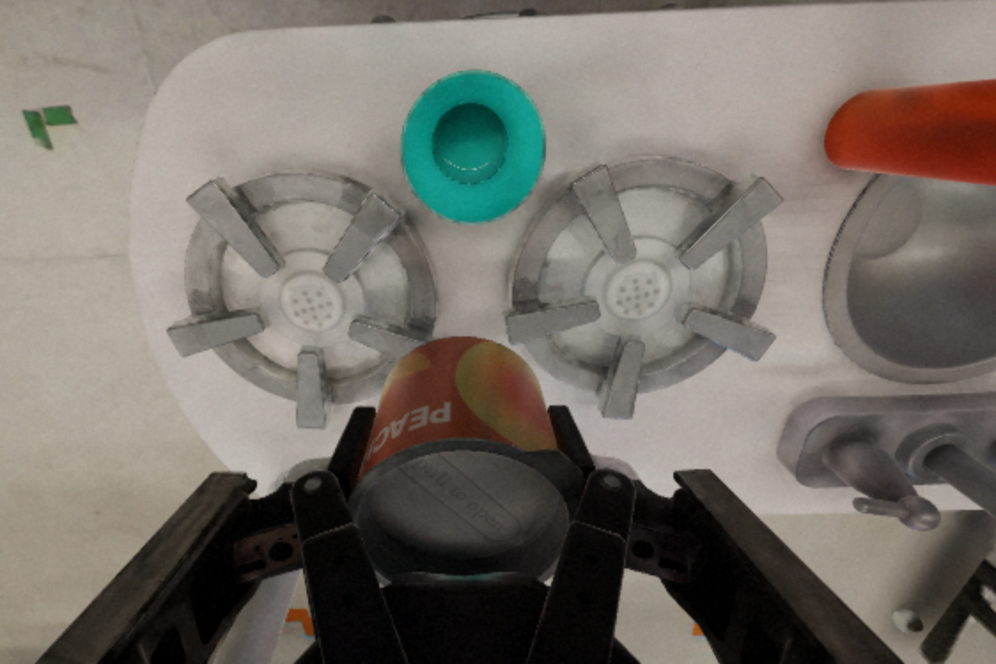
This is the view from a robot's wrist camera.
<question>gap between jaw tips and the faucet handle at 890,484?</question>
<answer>I estimate 24.2 cm.</answer>
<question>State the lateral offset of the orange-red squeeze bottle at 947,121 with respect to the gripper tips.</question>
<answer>From here, 17.2 cm right.</answer>
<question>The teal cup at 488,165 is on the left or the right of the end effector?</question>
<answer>I'm going with right.</answer>
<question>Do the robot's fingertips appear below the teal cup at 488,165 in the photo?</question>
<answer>Yes.</answer>
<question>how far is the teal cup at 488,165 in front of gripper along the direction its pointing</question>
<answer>Around 7.6 cm to go.</answer>
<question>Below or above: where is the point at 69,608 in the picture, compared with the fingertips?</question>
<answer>In the picture, the point at 69,608 is below the fingertips.</answer>
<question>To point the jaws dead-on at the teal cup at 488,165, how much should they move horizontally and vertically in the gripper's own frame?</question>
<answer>The gripper should go 1.3 cm right and 9.2 cm up.</answer>
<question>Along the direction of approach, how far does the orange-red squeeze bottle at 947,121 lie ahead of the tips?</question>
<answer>Something like 2.4 cm.</answer>
